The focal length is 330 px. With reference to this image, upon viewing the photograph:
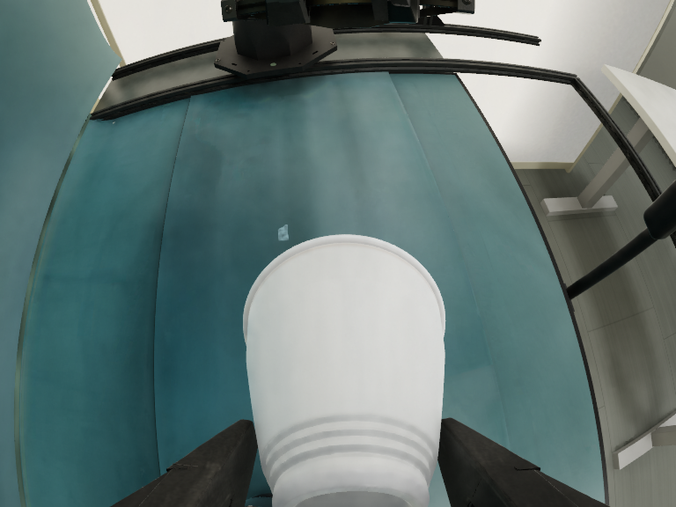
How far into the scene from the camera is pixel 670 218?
6.42 inches

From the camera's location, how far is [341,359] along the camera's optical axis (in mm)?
72

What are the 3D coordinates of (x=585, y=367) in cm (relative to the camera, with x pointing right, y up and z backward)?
(27.6, -12.7, -28.4)

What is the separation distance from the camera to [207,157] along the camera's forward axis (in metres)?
0.420

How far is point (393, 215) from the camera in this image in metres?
0.372

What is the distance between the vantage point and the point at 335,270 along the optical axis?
100mm

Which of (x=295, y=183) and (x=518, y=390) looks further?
(x=295, y=183)

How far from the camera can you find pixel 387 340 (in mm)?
79

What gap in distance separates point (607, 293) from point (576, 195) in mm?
502

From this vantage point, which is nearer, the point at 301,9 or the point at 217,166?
the point at 301,9

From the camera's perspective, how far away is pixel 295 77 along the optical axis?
1.629 feet

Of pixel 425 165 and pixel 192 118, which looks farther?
pixel 192 118

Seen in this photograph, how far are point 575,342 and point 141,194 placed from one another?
1.882ft

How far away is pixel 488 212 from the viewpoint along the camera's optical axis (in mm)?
375

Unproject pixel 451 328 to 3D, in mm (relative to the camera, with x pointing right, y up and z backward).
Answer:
(113, -75, -311)

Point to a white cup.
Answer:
(348,326)

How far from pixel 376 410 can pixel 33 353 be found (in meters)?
0.469

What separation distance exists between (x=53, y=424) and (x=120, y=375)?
0.423ft
